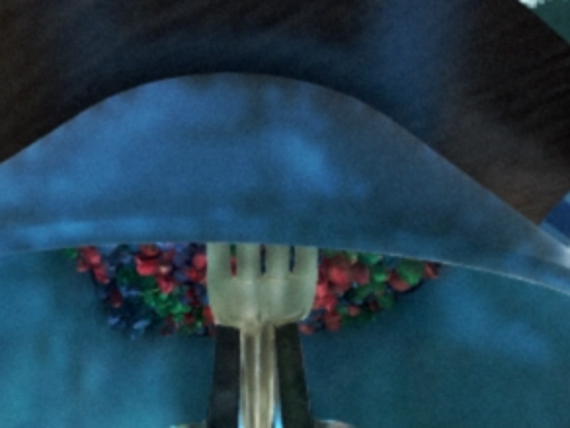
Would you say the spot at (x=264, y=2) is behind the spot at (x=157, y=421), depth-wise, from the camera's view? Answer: no
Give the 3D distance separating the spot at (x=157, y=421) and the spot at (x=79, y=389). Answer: about 3.4 centimetres
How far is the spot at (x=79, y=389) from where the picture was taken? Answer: about 15.9 centimetres
